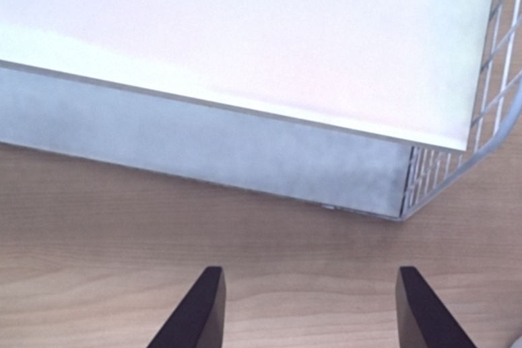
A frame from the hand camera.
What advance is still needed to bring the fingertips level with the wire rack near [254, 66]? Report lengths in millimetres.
112 mm
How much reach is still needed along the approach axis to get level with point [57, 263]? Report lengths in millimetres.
190 mm
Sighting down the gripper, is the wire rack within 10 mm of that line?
No
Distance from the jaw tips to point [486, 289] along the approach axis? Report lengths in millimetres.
172 mm
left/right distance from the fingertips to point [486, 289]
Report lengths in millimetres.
135 mm right
